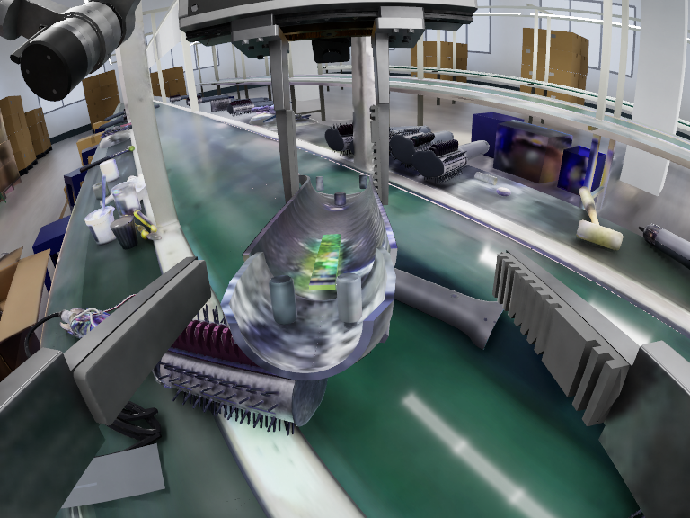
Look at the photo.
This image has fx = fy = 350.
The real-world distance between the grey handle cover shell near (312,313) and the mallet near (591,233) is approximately 0.558 m.
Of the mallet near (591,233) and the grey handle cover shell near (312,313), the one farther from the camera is the mallet.
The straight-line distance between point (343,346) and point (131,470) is 0.262 m.
